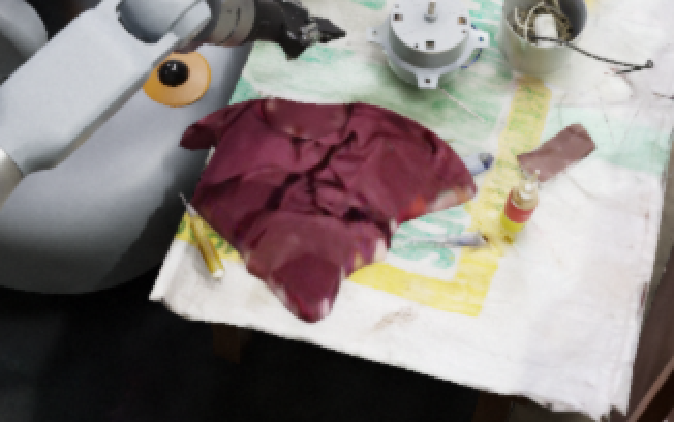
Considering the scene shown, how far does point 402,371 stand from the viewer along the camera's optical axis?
2184 mm

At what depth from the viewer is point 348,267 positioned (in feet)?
6.074

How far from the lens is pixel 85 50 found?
1.644 m

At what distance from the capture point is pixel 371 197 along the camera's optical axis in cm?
187.4

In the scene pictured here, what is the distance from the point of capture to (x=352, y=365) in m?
2.186

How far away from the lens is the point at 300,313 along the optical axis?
1.824m

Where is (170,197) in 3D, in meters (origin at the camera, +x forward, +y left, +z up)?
(2.062, 0.218, 0.018)

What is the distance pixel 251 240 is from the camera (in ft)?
6.099

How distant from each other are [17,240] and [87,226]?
93 mm

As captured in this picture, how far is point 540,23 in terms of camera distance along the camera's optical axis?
1.998 m

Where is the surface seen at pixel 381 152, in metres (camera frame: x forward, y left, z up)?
(1.889, -0.054, 0.071)

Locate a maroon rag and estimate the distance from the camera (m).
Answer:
[354, 178], 1.873 m

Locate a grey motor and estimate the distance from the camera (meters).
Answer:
(443, 52), 1.929 meters

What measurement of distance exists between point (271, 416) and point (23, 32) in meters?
0.630

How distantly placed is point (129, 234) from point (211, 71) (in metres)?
0.249
